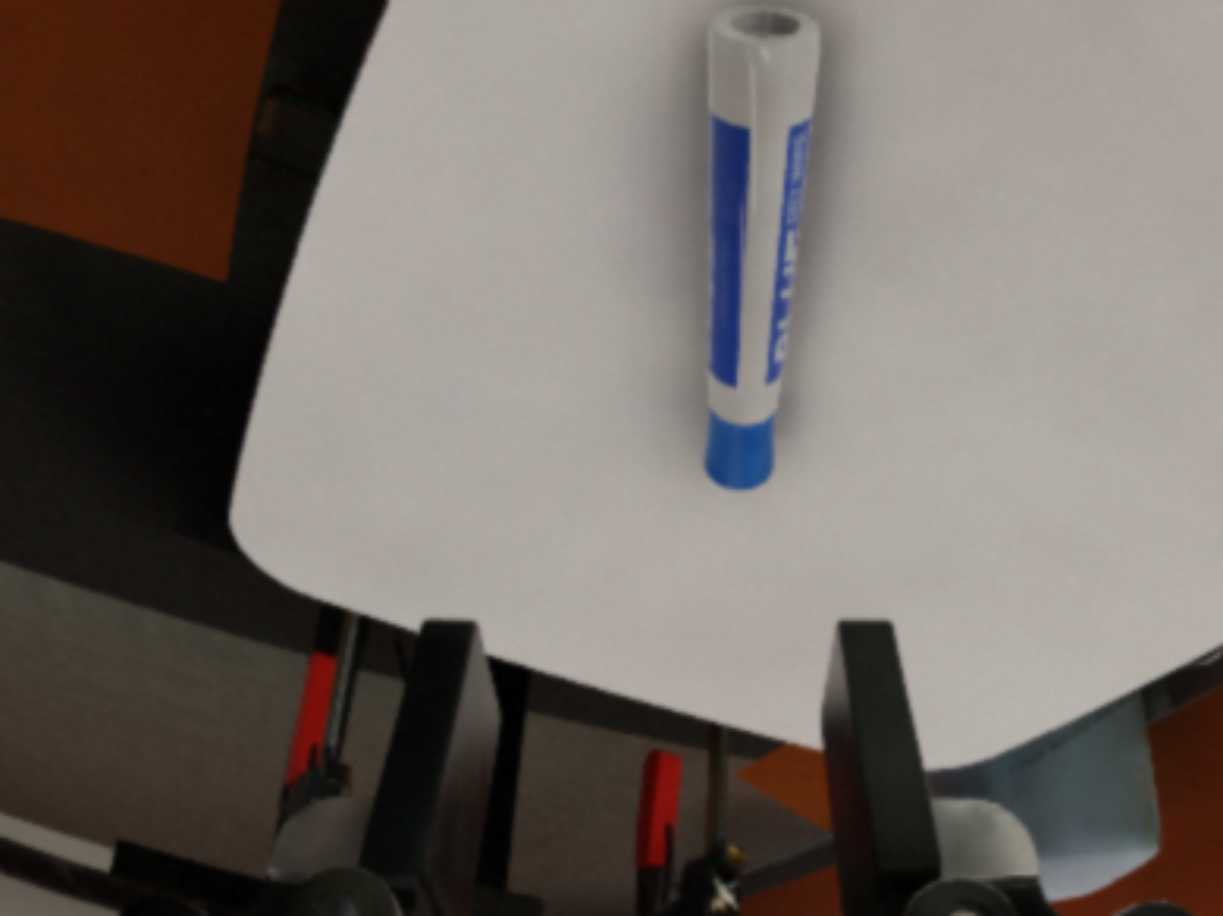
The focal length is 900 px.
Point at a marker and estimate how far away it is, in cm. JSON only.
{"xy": [763, 227], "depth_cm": 15.7}
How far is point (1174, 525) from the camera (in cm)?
25.8
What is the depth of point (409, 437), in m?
0.234
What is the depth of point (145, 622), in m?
1.661
